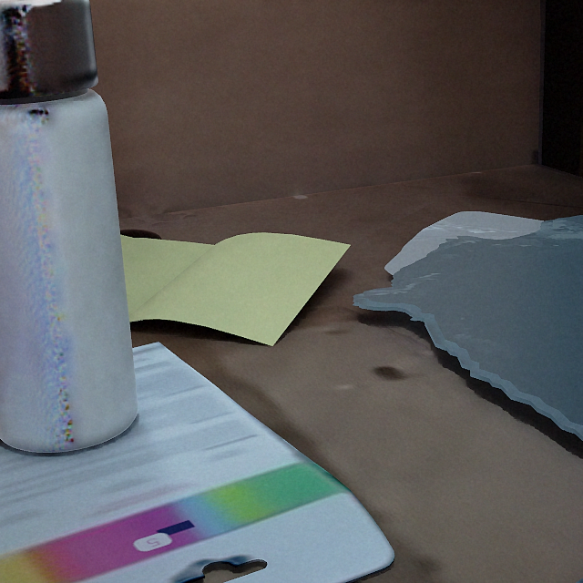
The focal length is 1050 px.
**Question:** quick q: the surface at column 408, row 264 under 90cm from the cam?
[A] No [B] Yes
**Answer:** [B]

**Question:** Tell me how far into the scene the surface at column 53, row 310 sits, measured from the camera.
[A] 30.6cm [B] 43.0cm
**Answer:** [B]

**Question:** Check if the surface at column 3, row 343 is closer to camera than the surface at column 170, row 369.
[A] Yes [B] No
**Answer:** [A]

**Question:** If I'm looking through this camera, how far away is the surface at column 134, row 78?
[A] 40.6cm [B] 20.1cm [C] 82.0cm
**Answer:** [C]

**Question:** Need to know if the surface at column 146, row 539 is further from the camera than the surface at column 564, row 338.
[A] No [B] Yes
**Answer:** [A]

